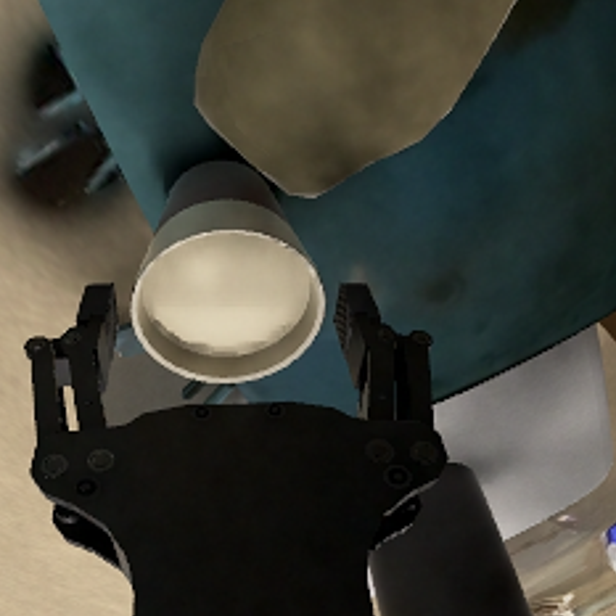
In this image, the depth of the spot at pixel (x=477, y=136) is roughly 23.2 cm.
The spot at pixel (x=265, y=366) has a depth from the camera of 19.1 cm.
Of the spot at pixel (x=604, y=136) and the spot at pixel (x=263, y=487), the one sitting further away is the spot at pixel (x=604, y=136).
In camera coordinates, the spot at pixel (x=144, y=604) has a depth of 8.6 cm.
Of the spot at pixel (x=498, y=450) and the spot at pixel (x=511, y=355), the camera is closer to the spot at pixel (x=511, y=355).
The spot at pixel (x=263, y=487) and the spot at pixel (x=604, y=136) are 24.2 cm apart.
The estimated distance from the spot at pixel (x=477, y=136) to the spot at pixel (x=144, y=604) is 22.1 cm.
